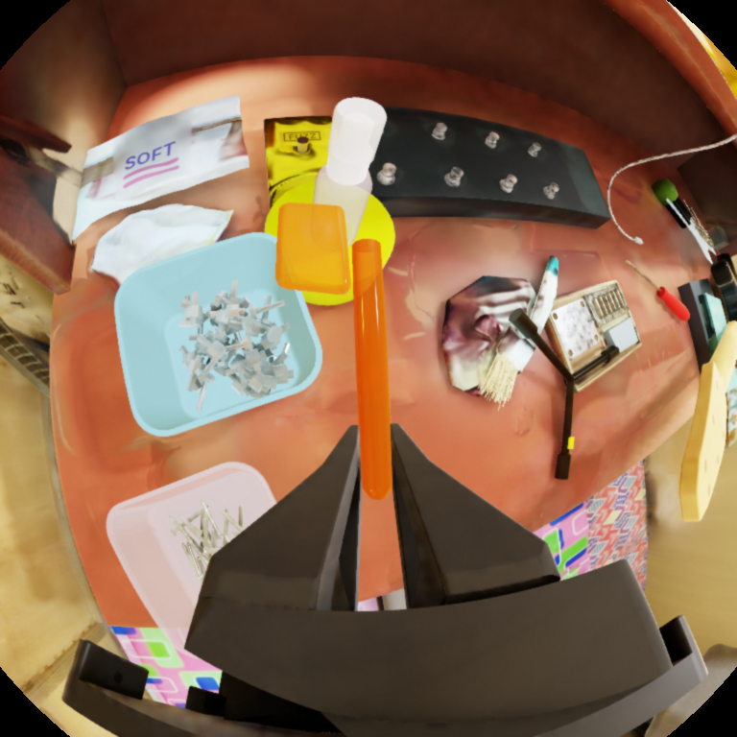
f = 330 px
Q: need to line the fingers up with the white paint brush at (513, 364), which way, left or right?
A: Right.
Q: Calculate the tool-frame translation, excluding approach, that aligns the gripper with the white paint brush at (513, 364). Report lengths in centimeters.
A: Right by 11.4 cm; down by 3.7 cm.
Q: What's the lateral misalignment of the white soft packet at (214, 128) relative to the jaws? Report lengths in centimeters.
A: Left by 13.6 cm.
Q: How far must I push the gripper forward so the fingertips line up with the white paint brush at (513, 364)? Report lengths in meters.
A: 0.122 m.
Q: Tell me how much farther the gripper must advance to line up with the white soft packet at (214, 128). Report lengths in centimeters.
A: 19.9 cm.
